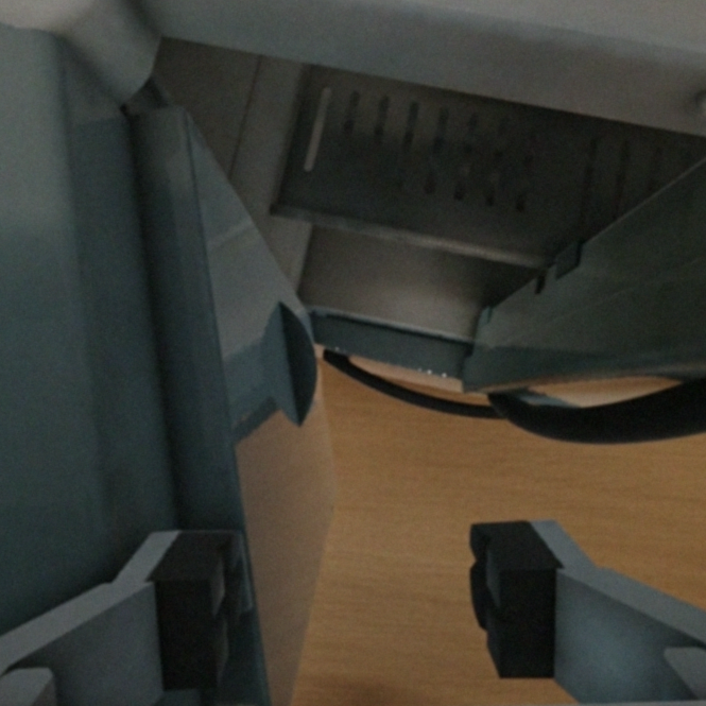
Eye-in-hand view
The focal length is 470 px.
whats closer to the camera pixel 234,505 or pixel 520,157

pixel 234,505

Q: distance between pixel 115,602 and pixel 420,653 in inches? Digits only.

26.3

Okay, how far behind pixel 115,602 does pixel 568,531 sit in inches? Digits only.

22.5

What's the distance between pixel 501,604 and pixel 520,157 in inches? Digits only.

11.1

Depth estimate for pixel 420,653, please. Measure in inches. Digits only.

24.4

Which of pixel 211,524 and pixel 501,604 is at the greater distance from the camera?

pixel 211,524

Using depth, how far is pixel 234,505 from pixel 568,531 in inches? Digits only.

25.3

